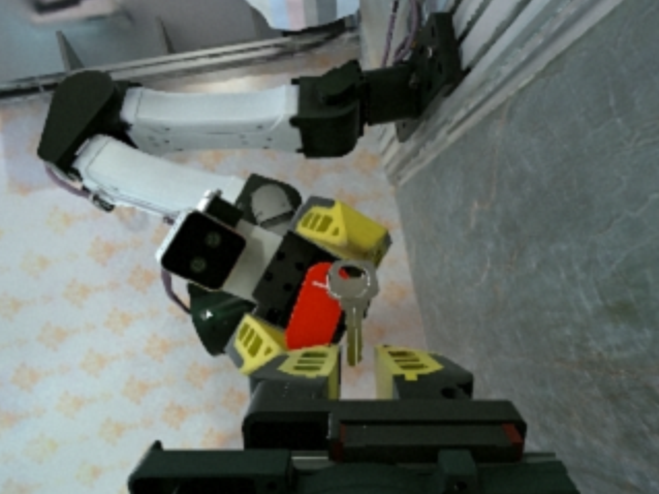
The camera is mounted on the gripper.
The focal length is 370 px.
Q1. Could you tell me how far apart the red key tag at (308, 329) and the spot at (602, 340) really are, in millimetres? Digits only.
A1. 204

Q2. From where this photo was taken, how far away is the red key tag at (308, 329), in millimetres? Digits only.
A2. 175

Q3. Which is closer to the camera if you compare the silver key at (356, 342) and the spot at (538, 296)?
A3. silver key at (356, 342)

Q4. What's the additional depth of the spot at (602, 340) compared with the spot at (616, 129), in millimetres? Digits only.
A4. 37

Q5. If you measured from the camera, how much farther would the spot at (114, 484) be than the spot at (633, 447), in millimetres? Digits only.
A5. 513

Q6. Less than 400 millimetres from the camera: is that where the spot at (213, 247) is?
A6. yes

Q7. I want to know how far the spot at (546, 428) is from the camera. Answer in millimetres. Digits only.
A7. 324

